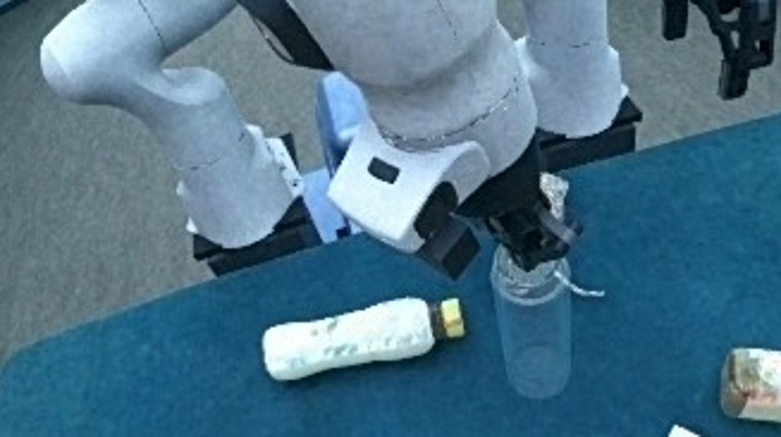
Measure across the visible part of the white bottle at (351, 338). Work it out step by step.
Physical span: about 20.0 cm
Edges: (262, 356), (443, 320)
Span in the image = sqrt((443 - 262)^2 + (356 - 320)^2) = 185 px
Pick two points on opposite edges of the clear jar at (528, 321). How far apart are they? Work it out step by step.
Physical span: about 6.4 cm
Edges: (499, 321), (570, 321)
Span in the image = 570 - 499 = 71 px
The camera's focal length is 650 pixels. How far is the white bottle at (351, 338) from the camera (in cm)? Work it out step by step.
Distance from the camera = focal length * physical span / span in the image = 650 * 20.0 / 185 = 70.3 cm
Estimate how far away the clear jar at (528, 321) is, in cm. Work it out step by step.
Distance from the camera = focal length * physical span / span in the image = 650 * 6.4 / 71 = 58.6 cm
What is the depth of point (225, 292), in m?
0.841
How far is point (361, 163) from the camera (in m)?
0.351
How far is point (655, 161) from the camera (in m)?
0.802
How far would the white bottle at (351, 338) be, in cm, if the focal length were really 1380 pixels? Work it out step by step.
Distance from the camera = focal length * physical span / span in the image = 1380 * 20.0 / 185 = 149.2 cm
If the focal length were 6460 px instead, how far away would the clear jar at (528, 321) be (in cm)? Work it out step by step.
Distance from the camera = focal length * physical span / span in the image = 6460 * 6.4 / 71 = 582.3 cm
